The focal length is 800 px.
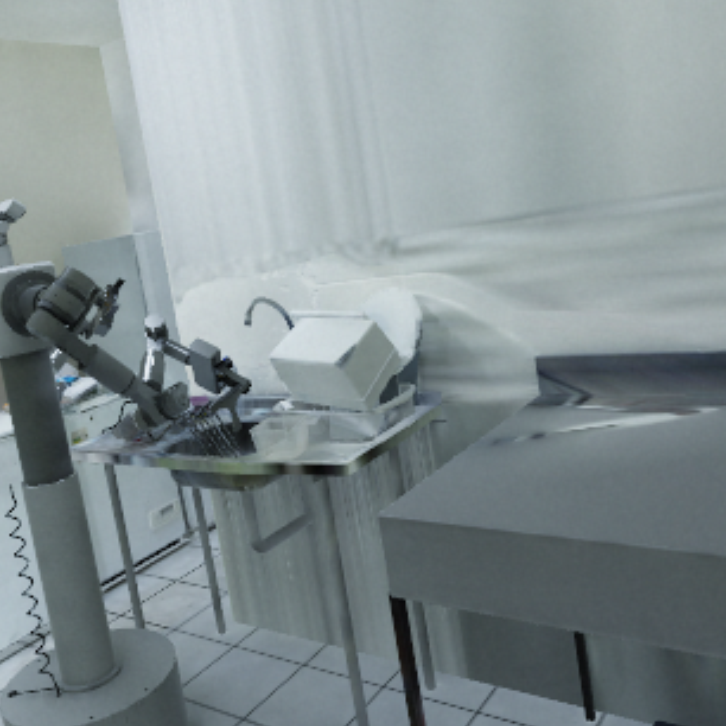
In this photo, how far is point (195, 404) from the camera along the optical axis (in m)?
2.805

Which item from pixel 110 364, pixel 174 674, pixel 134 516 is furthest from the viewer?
pixel 134 516

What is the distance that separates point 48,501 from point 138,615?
28.91 inches

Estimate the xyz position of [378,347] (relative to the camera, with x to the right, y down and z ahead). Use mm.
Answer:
(38, -41, 2150)

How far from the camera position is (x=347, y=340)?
6.915 ft

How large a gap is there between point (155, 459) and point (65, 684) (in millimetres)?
676

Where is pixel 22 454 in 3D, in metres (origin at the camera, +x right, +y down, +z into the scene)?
(-0.944, 0.256, 2.176)

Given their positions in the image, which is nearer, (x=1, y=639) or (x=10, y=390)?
(x=10, y=390)

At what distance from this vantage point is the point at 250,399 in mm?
2821

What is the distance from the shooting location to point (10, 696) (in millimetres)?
2292

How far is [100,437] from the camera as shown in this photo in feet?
9.043

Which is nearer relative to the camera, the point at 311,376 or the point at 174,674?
the point at 311,376

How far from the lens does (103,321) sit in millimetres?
2700

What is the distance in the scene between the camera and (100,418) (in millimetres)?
3545

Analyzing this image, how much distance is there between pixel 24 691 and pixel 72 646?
0.223 meters

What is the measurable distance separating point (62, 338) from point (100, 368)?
0.124 meters

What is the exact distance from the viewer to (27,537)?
316.4 centimetres
